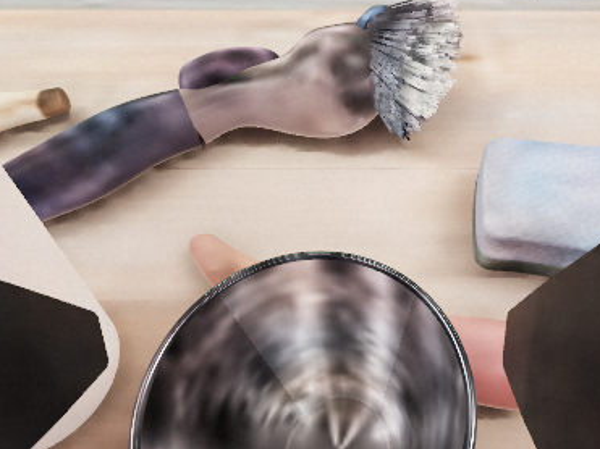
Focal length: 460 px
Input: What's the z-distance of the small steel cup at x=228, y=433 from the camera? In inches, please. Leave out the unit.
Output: 5.1
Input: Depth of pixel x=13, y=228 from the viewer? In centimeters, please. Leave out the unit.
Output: 12.7
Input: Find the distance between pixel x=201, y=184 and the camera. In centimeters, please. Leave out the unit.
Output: 24.1
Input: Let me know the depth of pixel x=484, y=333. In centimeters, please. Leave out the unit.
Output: 14.3
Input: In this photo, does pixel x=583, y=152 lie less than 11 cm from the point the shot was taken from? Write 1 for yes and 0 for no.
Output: 0
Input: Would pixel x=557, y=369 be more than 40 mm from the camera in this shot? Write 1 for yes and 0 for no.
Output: 1
